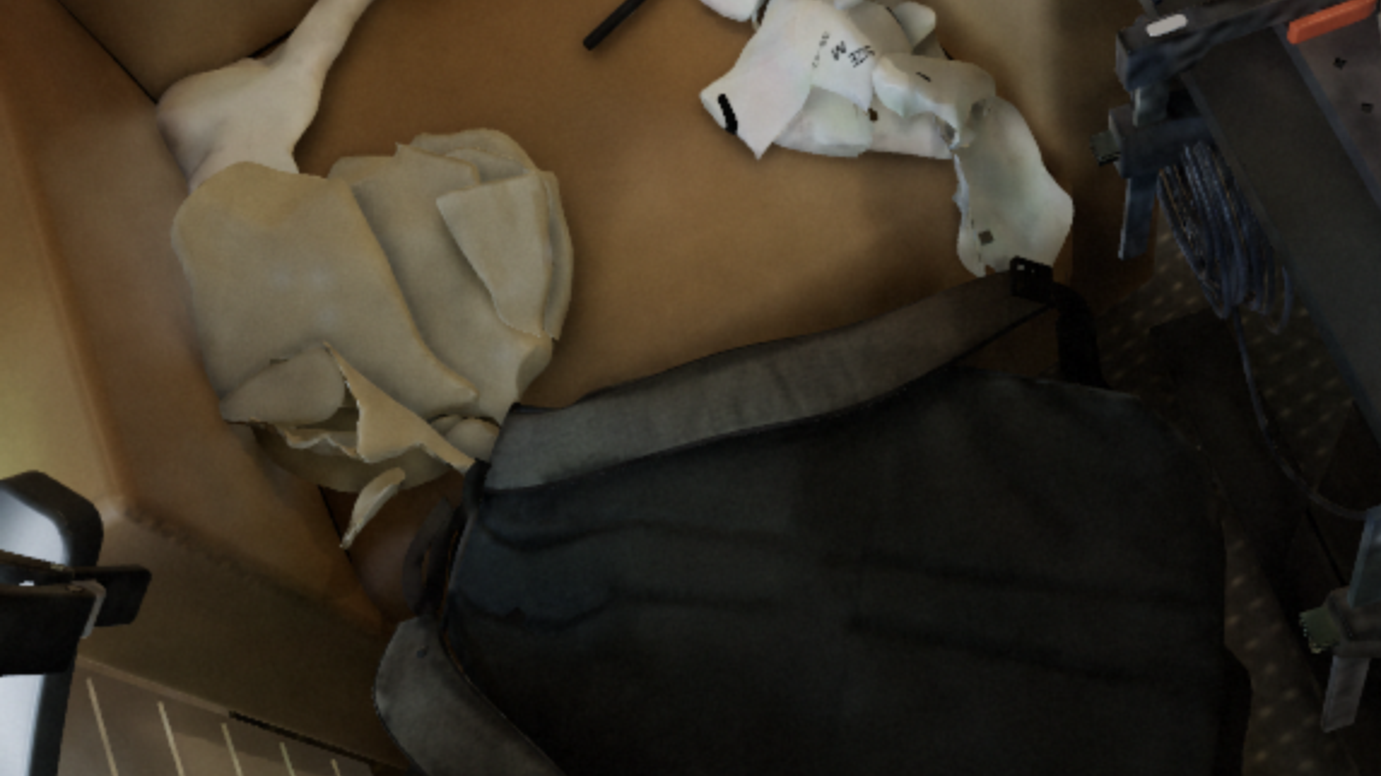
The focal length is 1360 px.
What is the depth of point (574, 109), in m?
1.042
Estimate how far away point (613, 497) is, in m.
0.835
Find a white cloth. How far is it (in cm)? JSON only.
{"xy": [237, 124], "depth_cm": 107.4}
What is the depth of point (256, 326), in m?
0.895
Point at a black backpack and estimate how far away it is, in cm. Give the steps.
Pixel: (815, 533)
Edge pixels: (415, 538), (1224, 538)
Span in the image = 1224 - 415 = 809 px
Actual span: about 49.3 cm
Distance from the camera = focal length * actual span / span in the image = 1360 * 49.3 / 809 = 82.9 cm
